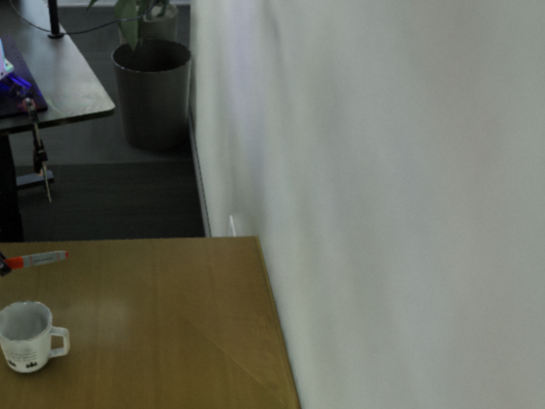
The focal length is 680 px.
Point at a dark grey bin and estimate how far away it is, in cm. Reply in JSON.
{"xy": [151, 117], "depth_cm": 305.8}
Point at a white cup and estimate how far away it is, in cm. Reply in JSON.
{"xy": [30, 321], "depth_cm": 119.4}
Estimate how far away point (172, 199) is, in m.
2.853
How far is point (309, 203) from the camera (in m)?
1.049
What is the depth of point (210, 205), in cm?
247.8
